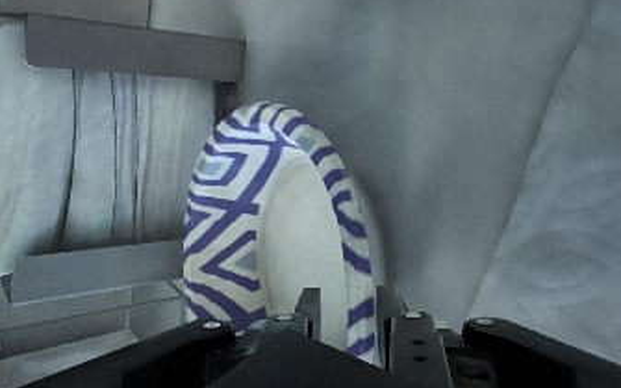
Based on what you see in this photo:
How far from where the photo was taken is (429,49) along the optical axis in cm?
20.0

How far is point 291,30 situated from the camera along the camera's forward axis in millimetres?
274

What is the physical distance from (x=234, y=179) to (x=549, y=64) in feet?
0.561

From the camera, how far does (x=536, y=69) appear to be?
0.164 meters

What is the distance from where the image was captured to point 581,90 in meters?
0.150

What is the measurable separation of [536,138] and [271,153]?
13.4 cm

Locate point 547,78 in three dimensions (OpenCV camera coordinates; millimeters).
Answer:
(73, -36, 162)

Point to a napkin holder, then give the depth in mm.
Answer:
[56,38], 258 mm

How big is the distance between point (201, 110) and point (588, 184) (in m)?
0.229

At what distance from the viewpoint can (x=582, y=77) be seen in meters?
0.149

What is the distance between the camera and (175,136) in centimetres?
31.7

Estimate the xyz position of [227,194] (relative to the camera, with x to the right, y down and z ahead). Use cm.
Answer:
(-4.2, -0.2, 29.2)

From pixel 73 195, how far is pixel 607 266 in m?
0.248

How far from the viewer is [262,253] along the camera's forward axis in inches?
12.07

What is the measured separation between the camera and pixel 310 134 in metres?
0.205
